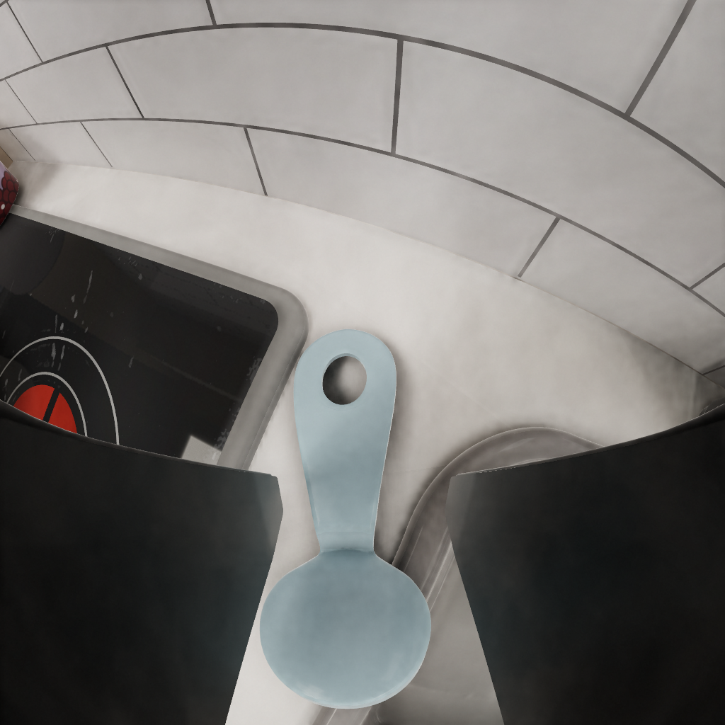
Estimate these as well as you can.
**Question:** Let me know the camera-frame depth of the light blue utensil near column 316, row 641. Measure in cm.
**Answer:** around 6.4 cm

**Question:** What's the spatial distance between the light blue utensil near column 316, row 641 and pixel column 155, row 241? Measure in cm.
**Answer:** around 14.6 cm

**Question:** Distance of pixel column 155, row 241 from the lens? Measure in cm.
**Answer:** around 12.6 cm

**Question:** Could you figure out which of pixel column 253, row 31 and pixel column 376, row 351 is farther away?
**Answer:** pixel column 376, row 351

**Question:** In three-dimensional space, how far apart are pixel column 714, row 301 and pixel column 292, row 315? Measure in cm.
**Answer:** around 13.7 cm

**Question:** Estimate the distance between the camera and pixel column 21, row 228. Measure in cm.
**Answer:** around 12.9 cm

